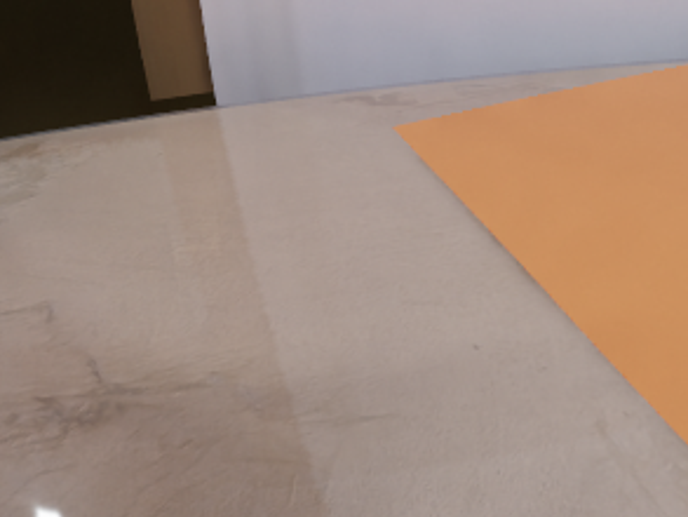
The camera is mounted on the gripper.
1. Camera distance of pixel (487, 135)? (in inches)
14.4 inches from the camera.
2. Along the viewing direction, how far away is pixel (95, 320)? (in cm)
Looks like 27.5 centimetres.
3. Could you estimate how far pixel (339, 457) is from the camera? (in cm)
The camera is 20.7 centimetres from pixel (339, 457).
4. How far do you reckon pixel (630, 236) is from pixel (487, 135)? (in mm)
116 millimetres or so.
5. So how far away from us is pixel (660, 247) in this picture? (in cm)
It's roughly 26.5 centimetres from the lens.
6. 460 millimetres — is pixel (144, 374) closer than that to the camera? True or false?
true
